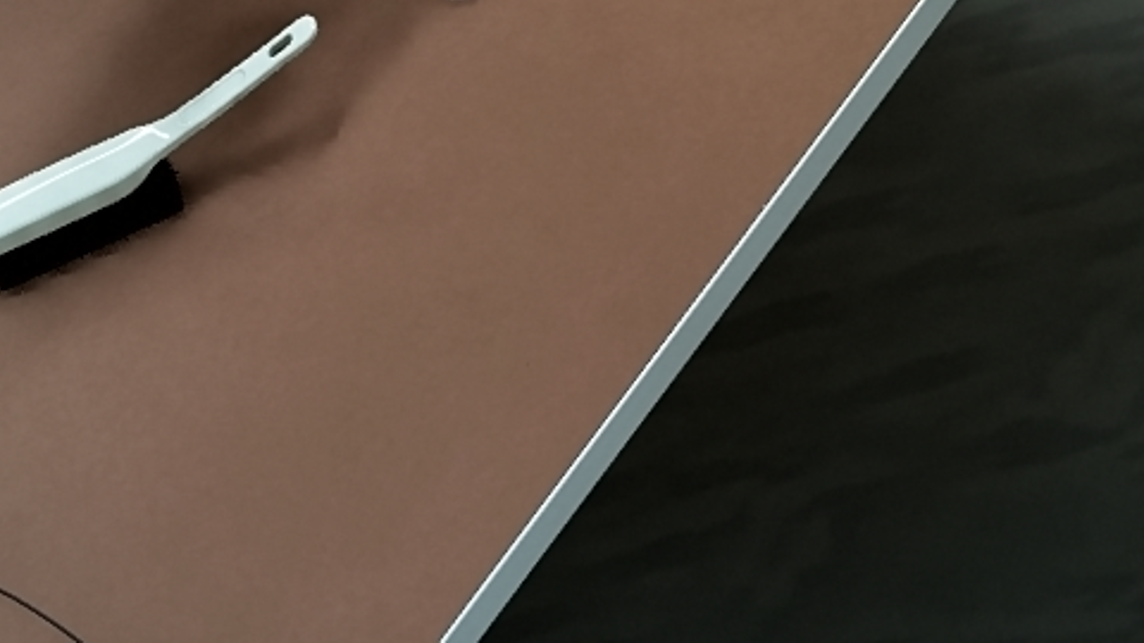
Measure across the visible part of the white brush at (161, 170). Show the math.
Real size ≈ 6.0 cm
Opposite edges: (138, 128), (183, 207)
Apparent size = √((183 − 138)² + (207 − 128)²) = 91 px
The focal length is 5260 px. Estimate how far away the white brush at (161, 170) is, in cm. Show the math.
Depth = focal length × real size / apparent size = 5260 × 6.0 / 91 = 346.8 cm
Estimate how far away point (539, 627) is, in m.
3.95
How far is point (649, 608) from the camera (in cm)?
392.4
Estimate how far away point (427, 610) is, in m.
3.11
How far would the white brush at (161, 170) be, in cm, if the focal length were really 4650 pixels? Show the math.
Depth = focal length × real size / apparent size = 4650 × 6.0 / 91 = 306.6 cm
